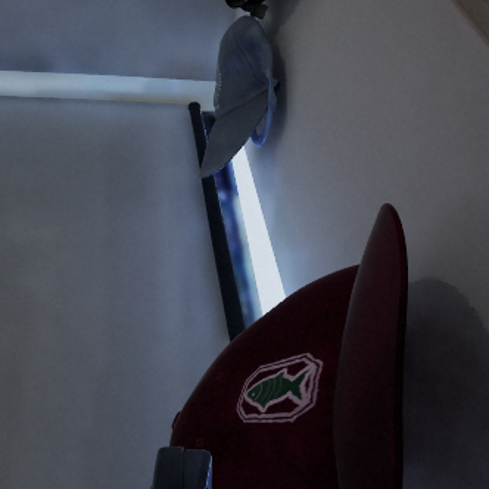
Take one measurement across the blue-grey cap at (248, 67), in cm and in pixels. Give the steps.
Real size ≈ 15.4 cm
Edge pixels: (234, 156), (257, 19)
Size in the image = √((257 - 234)² + (156 - 19)²) = 139 px
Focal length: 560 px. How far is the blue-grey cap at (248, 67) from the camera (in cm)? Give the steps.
Depth = focal length · real size / size in the image = 560 · 15.4 / 139 = 62.0 cm
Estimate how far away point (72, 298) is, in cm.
65.8
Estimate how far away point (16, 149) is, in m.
0.860
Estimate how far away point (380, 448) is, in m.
0.195
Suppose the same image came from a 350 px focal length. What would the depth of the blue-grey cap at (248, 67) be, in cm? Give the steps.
Depth = focal length · real size / size in the image = 350 · 15.4 / 139 = 38.8 cm
